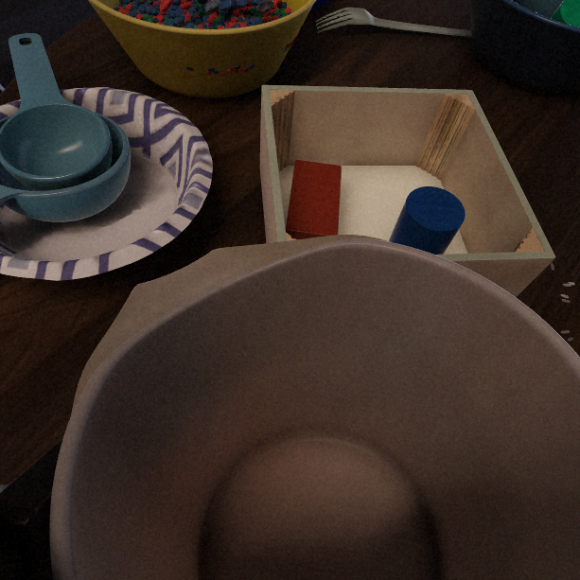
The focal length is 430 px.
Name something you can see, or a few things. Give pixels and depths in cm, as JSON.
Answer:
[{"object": "green block", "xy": [574, 4], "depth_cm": 32.5}, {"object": "white fork", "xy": [351, 18], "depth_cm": 40.8}, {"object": "teal utensil", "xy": [46, 141], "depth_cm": 27.7}]

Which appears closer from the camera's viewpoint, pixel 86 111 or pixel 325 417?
pixel 325 417

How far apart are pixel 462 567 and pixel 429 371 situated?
0.177ft

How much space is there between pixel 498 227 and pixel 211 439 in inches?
7.97

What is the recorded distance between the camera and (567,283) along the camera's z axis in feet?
0.90

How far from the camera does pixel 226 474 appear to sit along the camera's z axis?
141 millimetres

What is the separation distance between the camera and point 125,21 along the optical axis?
0.28 meters

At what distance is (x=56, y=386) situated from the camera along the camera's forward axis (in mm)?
213

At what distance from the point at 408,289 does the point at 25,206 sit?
0.22m

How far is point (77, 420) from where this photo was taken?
0.197 ft

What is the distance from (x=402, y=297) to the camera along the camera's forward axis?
90 millimetres

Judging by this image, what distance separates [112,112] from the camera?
0.29 meters

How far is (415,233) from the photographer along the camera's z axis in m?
0.21

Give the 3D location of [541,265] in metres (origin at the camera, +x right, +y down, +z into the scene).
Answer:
(0.123, -0.012, 0.208)

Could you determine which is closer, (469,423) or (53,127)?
(469,423)

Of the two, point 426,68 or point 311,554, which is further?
point 426,68

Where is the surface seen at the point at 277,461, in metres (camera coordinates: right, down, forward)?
(-0.004, 0.060, 0.147)

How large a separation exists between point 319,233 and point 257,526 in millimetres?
150
